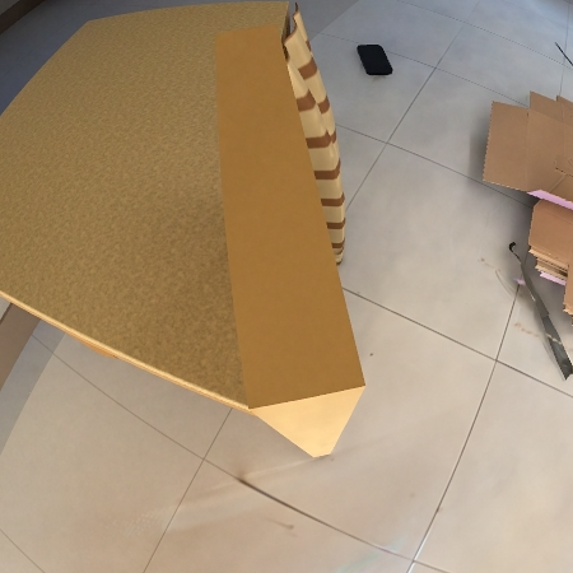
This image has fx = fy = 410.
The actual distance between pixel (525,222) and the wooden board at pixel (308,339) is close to 36 inches.
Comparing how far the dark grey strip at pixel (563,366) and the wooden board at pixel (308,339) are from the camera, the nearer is the wooden board.
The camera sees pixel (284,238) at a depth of 4 inches.
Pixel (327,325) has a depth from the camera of 4 inches.
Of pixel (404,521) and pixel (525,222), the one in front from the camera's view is pixel (404,521).
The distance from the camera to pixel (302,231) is 5 inches.
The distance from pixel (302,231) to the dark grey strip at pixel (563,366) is 31 inches.
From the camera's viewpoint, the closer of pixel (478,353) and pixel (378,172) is pixel (478,353).
